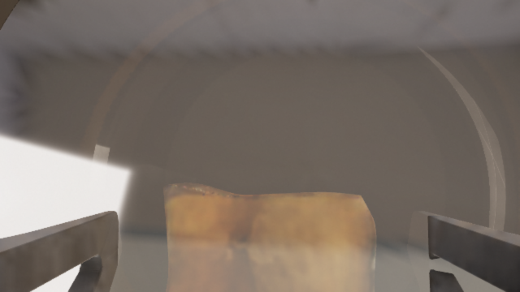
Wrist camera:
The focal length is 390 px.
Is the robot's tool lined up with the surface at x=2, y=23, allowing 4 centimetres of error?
No.
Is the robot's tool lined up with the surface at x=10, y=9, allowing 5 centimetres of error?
No.
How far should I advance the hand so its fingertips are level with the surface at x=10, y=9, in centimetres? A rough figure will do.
3 centimetres.
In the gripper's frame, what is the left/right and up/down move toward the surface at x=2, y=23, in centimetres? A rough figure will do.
Left by 9 centimetres / up by 6 centimetres.
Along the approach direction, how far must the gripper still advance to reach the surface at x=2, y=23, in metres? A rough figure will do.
0.03 metres.
